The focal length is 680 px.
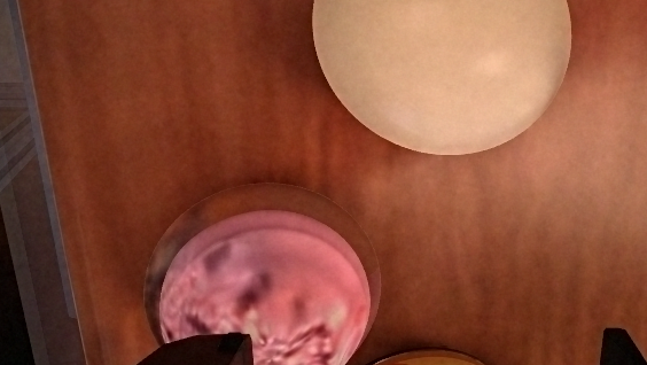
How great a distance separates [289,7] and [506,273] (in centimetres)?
9.4

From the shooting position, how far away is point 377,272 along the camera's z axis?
0.498ft

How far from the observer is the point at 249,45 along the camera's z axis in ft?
0.53

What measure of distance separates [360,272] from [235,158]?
0.153 feet

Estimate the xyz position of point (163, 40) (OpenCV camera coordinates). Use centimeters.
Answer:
(-3.6, -3.2, 16.0)

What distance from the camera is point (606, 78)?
0.17 m

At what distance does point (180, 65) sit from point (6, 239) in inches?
23.39

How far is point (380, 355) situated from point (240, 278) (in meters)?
0.08

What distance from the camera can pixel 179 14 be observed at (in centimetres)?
15.8

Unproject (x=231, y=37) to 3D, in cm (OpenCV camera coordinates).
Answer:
(-2.1, -3.3, 16.1)

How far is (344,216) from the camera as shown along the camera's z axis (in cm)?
14.7

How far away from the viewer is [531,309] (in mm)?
195

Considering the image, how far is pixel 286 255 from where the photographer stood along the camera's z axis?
13.3 centimetres

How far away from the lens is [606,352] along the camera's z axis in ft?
0.30
